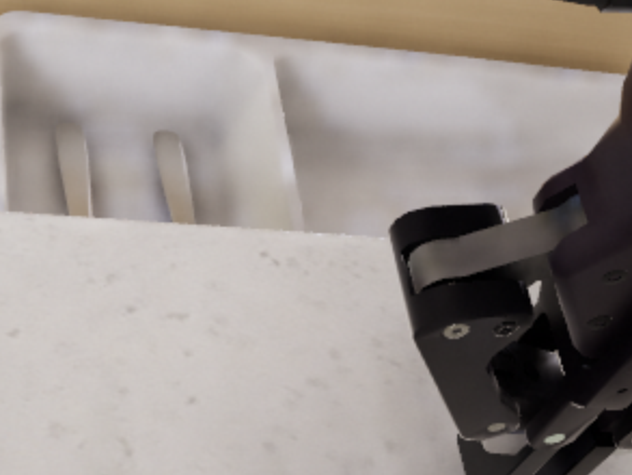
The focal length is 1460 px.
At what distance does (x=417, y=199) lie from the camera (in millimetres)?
678

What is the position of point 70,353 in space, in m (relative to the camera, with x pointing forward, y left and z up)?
(0.373, 0.064, -0.030)

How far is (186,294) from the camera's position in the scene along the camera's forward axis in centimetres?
39.7

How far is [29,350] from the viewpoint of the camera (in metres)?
0.370

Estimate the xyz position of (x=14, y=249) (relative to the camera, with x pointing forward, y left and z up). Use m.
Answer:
(0.388, 0.081, -0.003)

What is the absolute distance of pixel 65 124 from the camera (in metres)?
0.634

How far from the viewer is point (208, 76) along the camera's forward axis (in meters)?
0.641

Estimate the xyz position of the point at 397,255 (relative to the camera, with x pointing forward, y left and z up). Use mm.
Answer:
(296, -16, -4)

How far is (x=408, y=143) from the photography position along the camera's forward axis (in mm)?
692

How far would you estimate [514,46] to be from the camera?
0.686 metres

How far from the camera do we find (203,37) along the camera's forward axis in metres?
0.629

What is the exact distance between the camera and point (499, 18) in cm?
66.9
